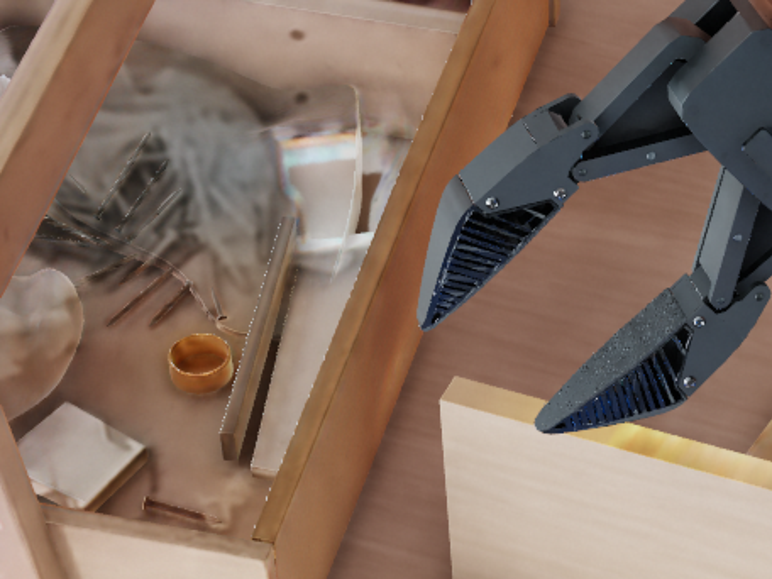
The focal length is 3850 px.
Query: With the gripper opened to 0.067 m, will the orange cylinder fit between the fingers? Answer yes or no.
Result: Yes.
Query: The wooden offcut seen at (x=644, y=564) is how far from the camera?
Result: 1.57 m.
